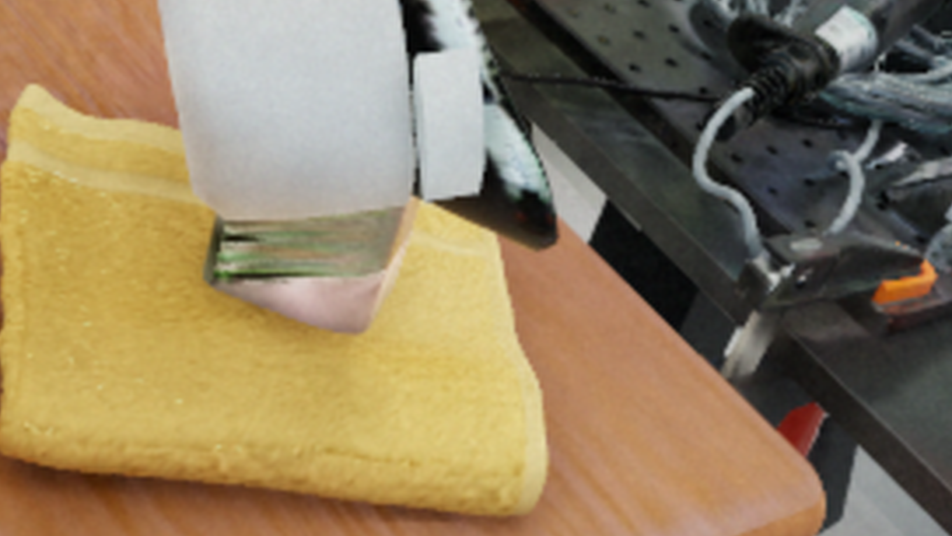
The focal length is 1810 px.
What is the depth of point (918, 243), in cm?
83.4
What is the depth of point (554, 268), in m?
0.69
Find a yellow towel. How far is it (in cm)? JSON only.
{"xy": [432, 436], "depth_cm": 56.6}
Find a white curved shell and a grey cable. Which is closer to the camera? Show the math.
White curved shell: pixel (351, 78), depth ≈ 47.5 cm
Grey cable: pixel (915, 103), depth ≈ 87.6 cm
Compare the depths: 47.5 < 87.6
Answer: white curved shell
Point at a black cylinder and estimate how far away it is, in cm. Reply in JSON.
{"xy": [848, 26], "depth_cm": 90.6}
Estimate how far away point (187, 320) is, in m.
0.59
